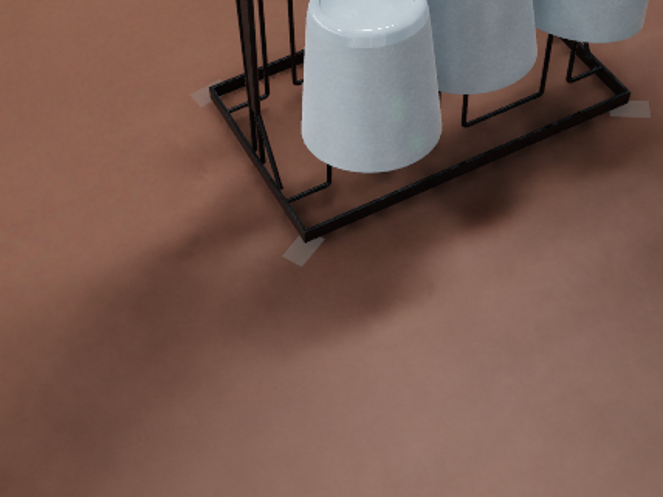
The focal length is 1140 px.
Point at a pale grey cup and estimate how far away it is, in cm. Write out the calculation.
Position in the image: (391, 121)
Opposite edges: (304, 71), (436, 71)
Apparent size = 436 - 304 = 132 px
Physical size ≈ 6.6 cm
Distance from the camera = focal length * physical size / apparent size = 1140 * 6.6 / 132 = 57.0 cm
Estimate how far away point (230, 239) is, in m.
0.680
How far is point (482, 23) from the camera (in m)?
0.589
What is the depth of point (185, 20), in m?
0.805
